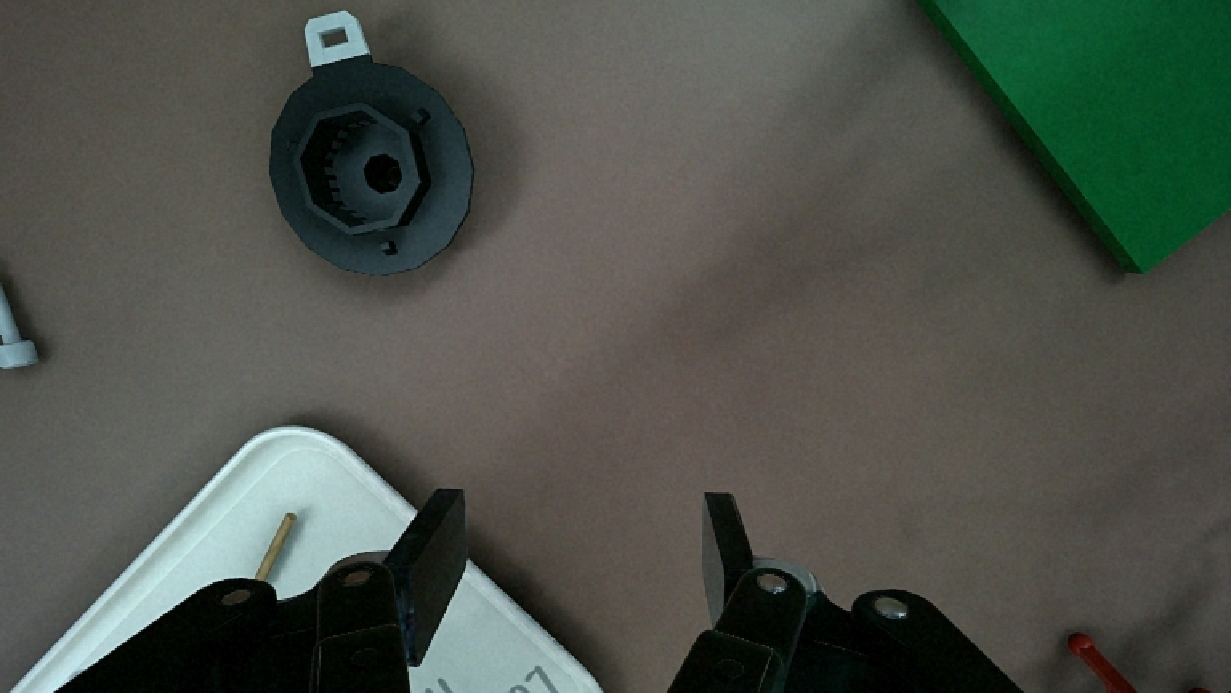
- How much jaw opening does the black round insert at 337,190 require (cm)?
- Best guess: 8.0 centimeters.
